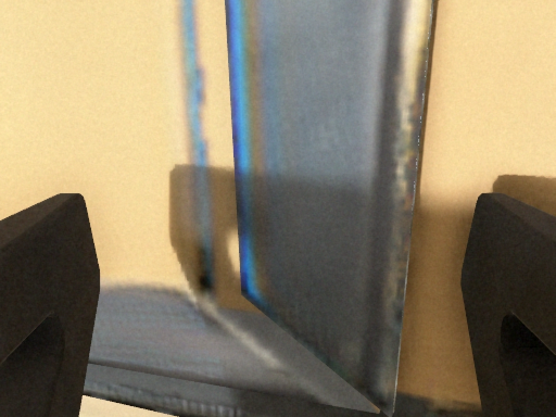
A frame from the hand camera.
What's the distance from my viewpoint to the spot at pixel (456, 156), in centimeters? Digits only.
8.7
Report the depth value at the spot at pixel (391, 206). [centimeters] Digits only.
8.9
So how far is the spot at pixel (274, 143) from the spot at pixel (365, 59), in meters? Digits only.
0.017
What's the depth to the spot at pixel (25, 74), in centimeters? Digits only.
9.6
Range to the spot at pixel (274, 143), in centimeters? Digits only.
9.0
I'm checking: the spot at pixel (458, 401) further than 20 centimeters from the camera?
Nope
